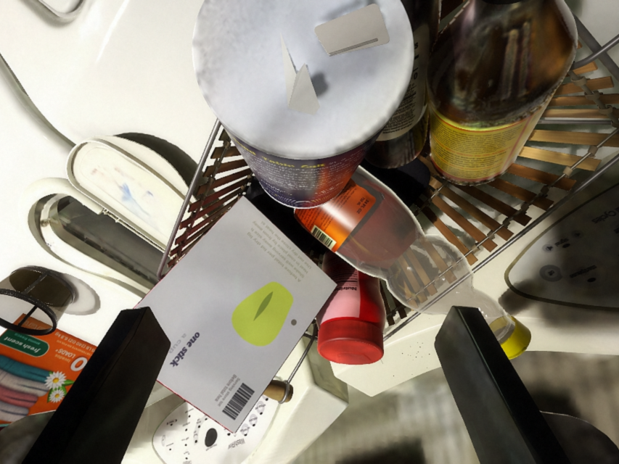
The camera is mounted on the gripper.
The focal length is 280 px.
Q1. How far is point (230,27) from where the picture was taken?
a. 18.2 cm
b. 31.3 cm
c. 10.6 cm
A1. c. 10.6 cm

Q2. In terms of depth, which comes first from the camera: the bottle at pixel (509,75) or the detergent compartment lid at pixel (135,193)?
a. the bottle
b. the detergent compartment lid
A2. a. the bottle

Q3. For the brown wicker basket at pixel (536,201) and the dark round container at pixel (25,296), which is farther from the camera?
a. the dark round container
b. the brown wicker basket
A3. a. the dark round container

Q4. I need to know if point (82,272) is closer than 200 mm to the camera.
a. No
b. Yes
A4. a. No

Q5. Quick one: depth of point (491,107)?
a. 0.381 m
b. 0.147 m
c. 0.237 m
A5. b. 0.147 m

